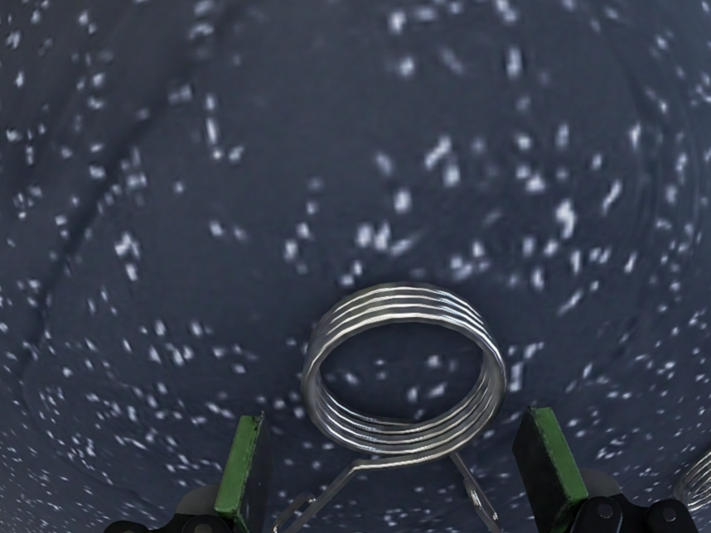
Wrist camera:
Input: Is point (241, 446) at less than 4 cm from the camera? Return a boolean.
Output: False
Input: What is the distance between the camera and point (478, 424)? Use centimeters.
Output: Around 11.1 cm.
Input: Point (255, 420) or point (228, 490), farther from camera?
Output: point (255, 420)
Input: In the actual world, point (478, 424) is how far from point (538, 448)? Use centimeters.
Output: roughly 2.0 cm
